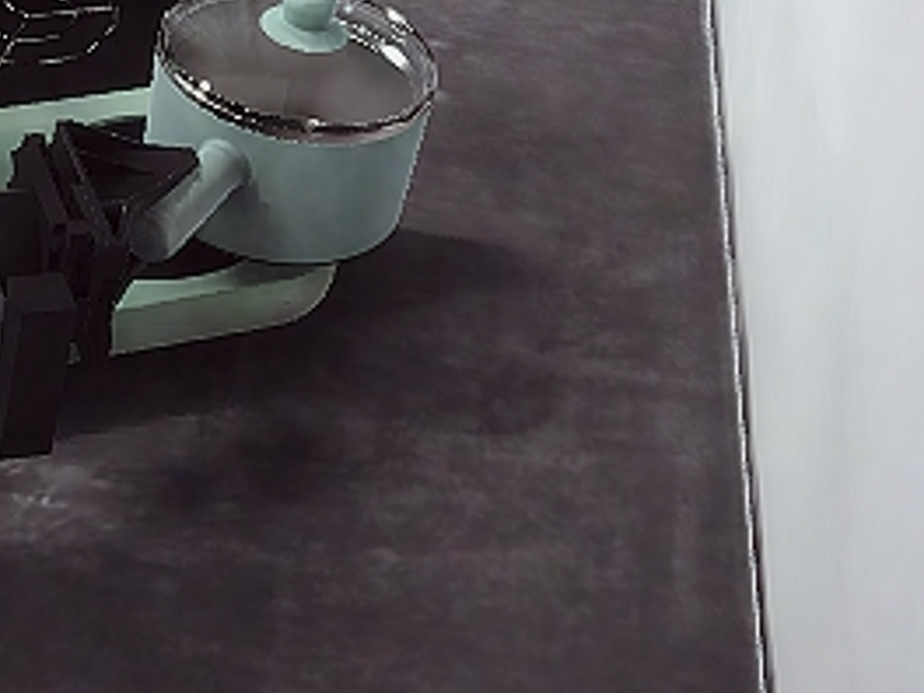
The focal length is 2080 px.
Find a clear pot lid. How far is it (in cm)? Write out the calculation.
Pixel: (236, 33)
Edge pixels: (164, 54), (434, 54)
Size in the image = 434 - 164 = 270 px
Actual size ≈ 15.7 cm
Depth = focal length × actual size / size in the image = 2080 × 15.7 / 270 = 120.9 cm
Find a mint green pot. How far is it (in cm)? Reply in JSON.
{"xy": [253, 204], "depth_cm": 112.3}
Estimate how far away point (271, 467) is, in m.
1.12
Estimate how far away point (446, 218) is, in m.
1.31
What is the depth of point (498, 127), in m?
1.39
